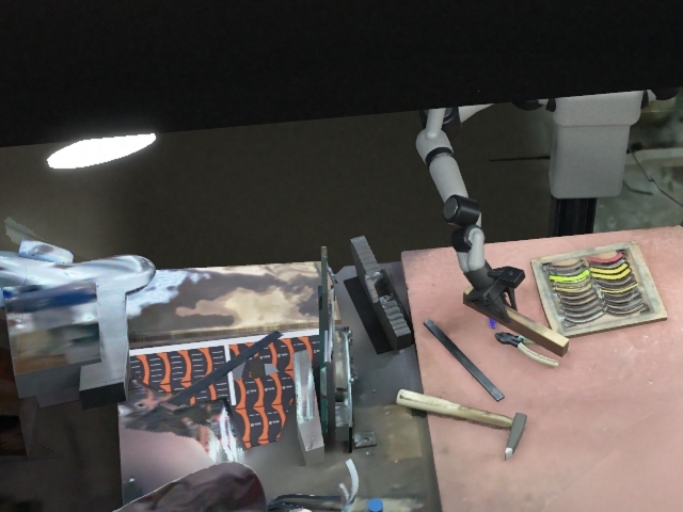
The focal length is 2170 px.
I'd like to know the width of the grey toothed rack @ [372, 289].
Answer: roughly 0.10 m
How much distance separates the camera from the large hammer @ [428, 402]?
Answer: roughly 4.61 m
